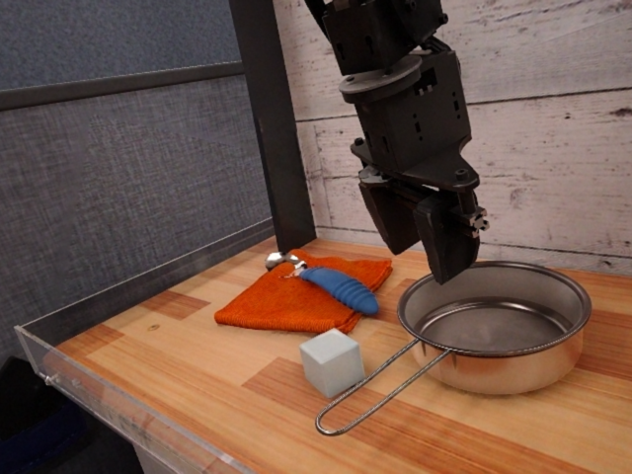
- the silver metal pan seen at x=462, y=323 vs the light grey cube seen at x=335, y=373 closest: the light grey cube
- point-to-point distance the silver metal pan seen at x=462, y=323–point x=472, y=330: 0.4 inches
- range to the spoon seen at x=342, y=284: 12.6 inches
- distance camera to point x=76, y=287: 15.5 inches
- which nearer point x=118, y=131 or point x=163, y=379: point x=163, y=379
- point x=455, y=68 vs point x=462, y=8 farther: point x=462, y=8
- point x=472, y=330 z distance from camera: 10.6 inches
